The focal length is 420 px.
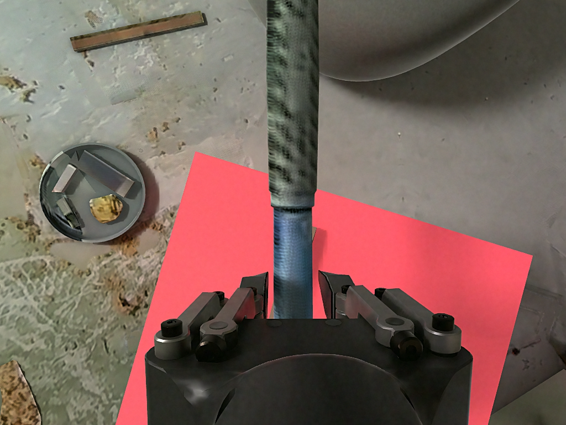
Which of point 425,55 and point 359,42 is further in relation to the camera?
point 425,55

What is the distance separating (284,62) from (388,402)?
0.571 feet

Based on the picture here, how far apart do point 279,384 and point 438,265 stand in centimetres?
30.7

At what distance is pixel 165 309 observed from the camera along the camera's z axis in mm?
324

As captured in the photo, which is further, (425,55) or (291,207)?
(425,55)

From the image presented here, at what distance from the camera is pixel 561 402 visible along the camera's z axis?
2.796 feet

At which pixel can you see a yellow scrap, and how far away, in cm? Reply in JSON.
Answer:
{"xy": [108, 212], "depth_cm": 74.5}

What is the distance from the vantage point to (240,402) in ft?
0.277

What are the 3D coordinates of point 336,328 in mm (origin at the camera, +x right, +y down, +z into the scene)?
(17, 38, 135)

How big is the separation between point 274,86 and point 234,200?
0.133 m

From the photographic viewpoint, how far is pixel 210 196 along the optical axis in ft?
1.076

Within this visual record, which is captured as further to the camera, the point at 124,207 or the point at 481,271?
the point at 124,207

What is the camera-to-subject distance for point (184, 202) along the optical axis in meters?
0.325

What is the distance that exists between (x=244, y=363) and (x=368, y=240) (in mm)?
250

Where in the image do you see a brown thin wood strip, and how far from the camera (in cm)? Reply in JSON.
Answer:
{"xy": [80, 45], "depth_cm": 74.1}

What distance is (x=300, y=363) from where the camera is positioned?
0.088 metres

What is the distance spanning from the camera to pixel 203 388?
10.4 cm

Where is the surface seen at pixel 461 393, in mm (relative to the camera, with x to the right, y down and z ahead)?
(48, 49, 113)

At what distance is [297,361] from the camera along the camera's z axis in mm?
89
